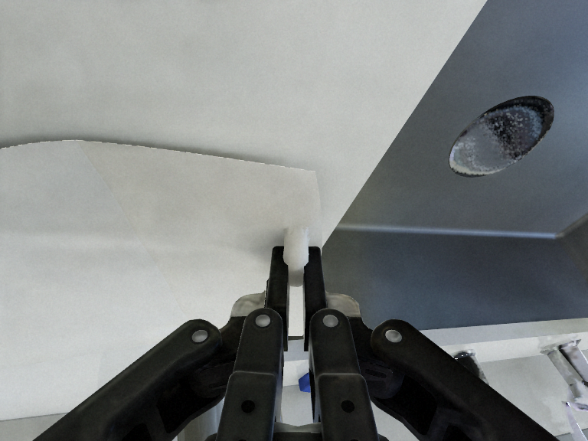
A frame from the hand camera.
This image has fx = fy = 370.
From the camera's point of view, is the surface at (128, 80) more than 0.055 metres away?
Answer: Yes
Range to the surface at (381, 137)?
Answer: That's 0.137 metres.
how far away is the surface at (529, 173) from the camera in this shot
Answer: It's about 0.466 metres away.
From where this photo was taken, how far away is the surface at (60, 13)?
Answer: I'd estimate 0.086 metres.
